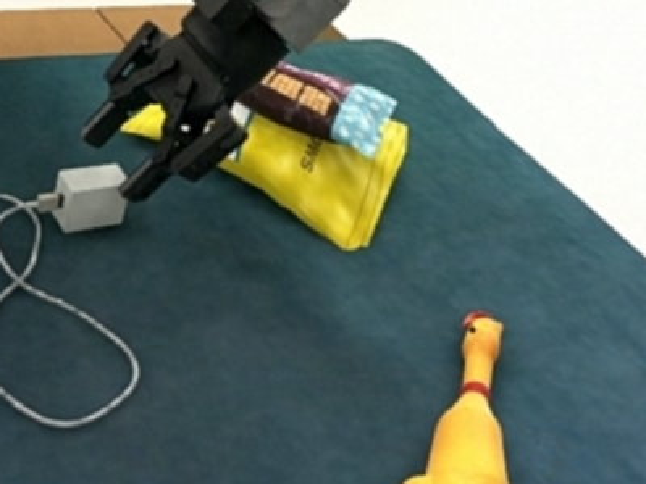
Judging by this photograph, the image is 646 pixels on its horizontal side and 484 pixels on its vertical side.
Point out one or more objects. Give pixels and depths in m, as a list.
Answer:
- white charger brick (94, 200): 0.675 m

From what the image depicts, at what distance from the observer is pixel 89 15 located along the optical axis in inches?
53.27

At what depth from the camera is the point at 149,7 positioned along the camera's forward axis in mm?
1437

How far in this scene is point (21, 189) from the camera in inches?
27.69

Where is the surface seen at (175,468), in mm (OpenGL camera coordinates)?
(-95, -146, -554)

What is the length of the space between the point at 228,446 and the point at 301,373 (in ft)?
0.31

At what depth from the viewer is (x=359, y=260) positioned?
783 millimetres

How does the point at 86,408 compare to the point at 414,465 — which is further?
the point at 414,465

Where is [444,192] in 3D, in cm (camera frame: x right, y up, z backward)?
(12.7, 5.1, -91.9)

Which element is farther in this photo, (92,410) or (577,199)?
(577,199)

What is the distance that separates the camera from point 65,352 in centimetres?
59.4

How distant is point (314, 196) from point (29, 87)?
11.18 inches

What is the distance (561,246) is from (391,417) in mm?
353

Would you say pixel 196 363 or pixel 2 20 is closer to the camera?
pixel 196 363

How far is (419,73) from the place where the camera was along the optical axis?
3.654ft

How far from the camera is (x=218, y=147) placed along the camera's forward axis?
65.4 centimetres

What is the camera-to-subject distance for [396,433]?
25.27 inches

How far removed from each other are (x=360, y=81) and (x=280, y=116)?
0.28 meters
